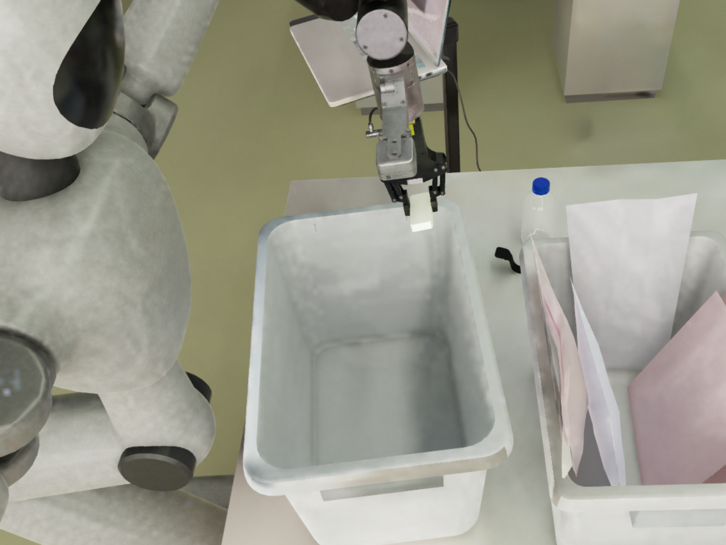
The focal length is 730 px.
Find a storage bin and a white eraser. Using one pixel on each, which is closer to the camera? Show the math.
Storage bin: pixel (345, 309), depth ≈ 118.6 cm
White eraser: pixel (425, 208), depth ≈ 99.1 cm
Depths: 99.1 < 118.6
Answer: white eraser
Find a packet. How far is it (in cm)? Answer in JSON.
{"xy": [710, 390], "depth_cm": 90.9}
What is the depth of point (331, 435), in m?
1.117
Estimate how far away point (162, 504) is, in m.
1.279
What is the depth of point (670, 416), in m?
0.973
